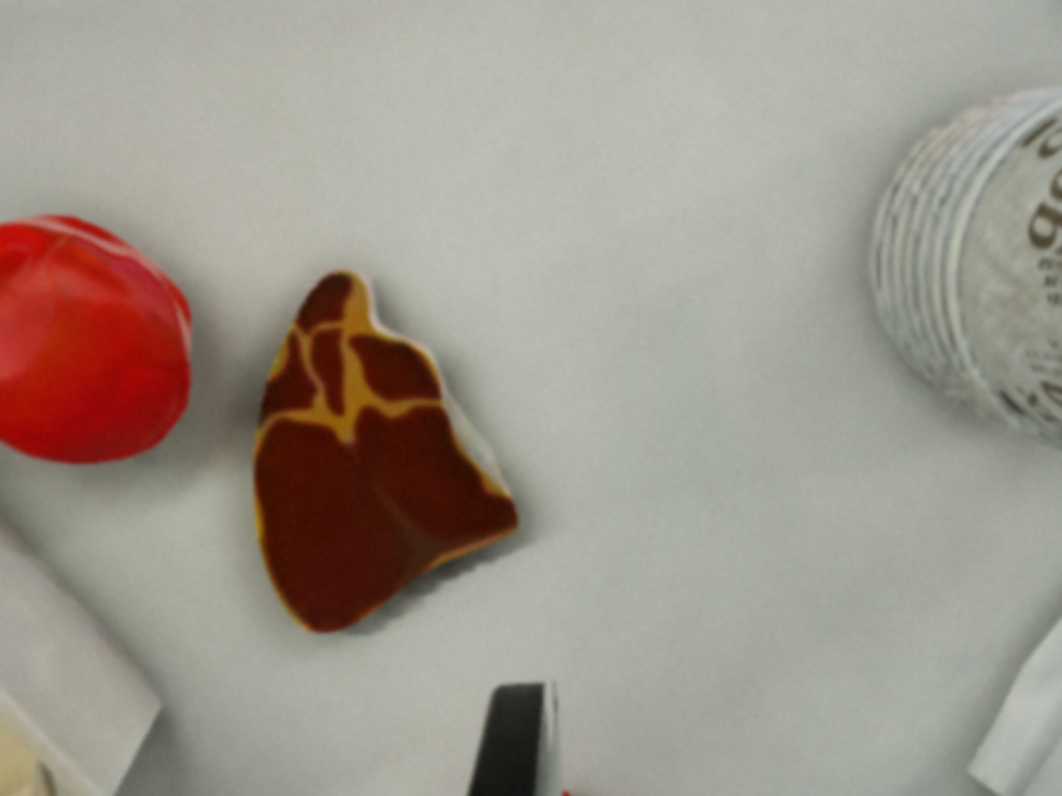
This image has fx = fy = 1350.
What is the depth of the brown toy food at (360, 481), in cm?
35.0
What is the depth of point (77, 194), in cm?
33.5
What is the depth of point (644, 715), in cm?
38.6
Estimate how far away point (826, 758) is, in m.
0.399
